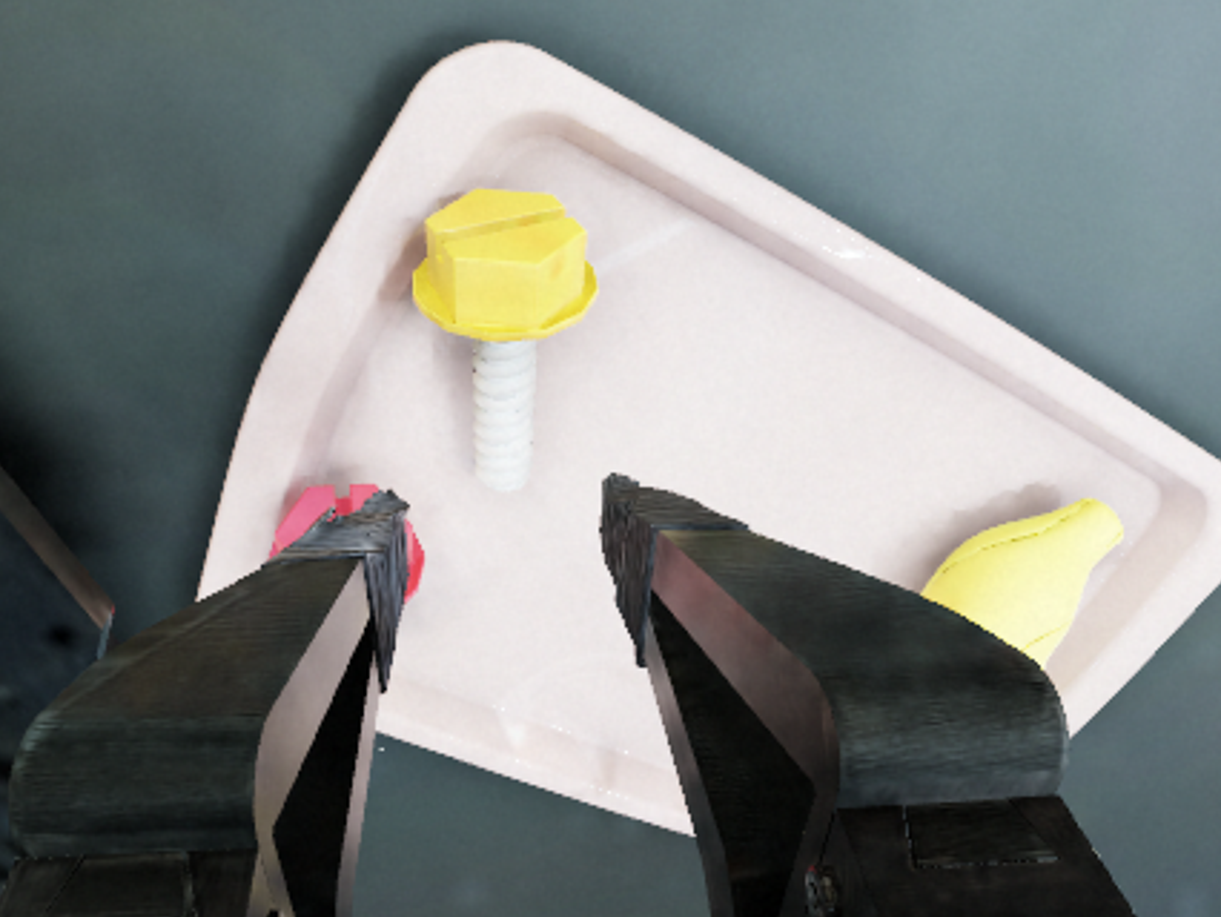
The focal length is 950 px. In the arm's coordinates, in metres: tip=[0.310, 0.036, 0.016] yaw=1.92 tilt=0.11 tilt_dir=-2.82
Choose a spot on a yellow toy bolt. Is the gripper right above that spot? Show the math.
Yellow toy bolt: at (534, 273)
Where the gripper would land: (491, 396)
Offset right in the image ≈ 0.007 m
Offset up in the image ≈ 0.028 m
Image right, in the arm's axes = (cos(yaw), sin(yaw)) = (cos(1.92), sin(1.92)) = (-0.342, 0.940)
Image up, in the arm's axes = (-sin(yaw), cos(yaw)) = (-0.940, -0.342)
Move = offset right × image right + offset up × image up = 0.007 × (-0.342, 0.940) + 0.028 × (-0.940, -0.342) = (-0.029, -0.003) m
Goal = tip + move = (0.310, 0.036) + (-0.029, -0.003) = (0.281, 0.033) m
Length of the move = √((-0.029)² + (-0.003)²) = 0.029 m
Lined up (within 0.02 m)? 0.029 ≥ 0.02, so no
